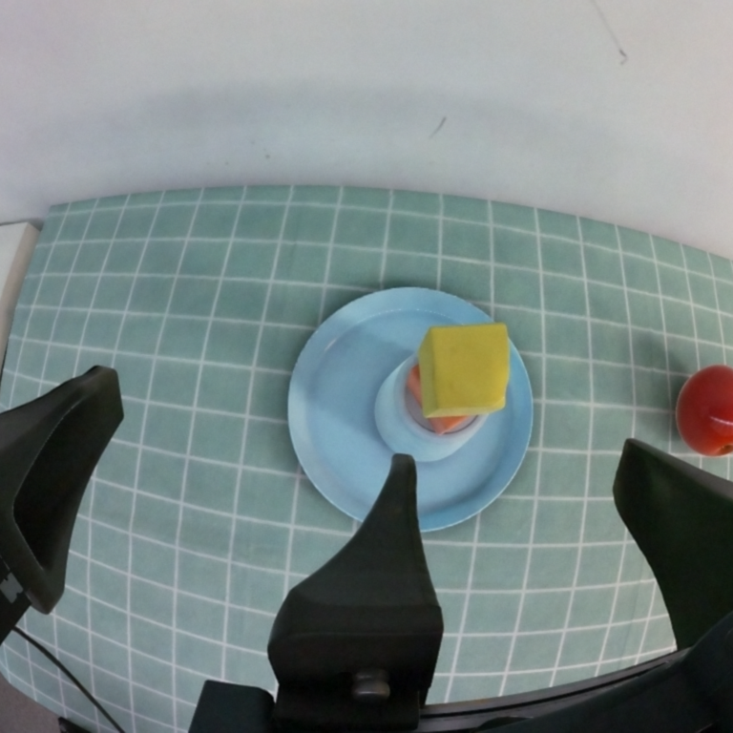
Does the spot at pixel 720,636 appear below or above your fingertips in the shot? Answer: Below.
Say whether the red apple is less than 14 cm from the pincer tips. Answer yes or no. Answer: No.
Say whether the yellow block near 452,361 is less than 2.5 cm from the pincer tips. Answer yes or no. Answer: No.
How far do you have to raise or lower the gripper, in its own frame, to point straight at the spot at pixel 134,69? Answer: 20.2 cm up.
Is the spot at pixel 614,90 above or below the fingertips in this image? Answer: Above.
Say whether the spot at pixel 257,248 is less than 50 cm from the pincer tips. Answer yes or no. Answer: Yes.
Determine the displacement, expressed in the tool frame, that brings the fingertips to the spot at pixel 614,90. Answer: 11.8 cm right; 18.0 cm up; 15.1 cm forward.
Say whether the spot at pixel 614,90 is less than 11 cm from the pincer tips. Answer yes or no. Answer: No.
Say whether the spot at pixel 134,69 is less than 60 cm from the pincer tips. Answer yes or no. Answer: Yes.
